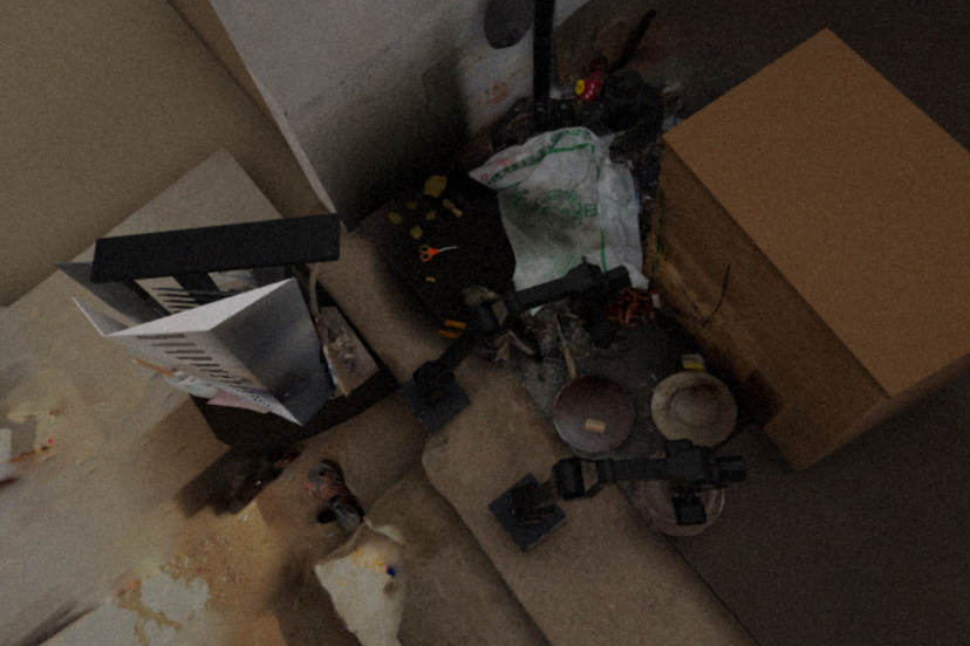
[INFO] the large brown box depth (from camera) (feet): 5
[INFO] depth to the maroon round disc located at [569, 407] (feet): 6
